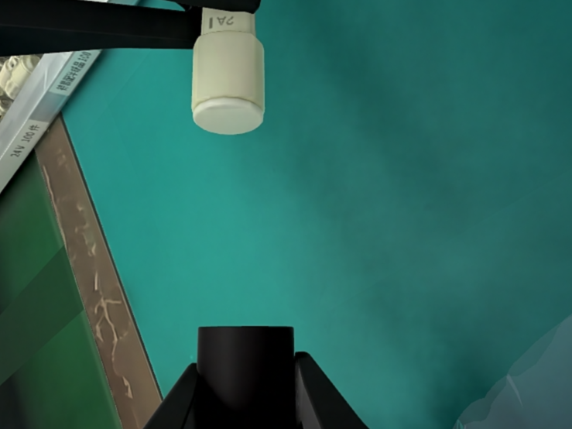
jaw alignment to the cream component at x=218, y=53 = left 7 mm / up 69 mm
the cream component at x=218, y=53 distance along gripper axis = 42 mm
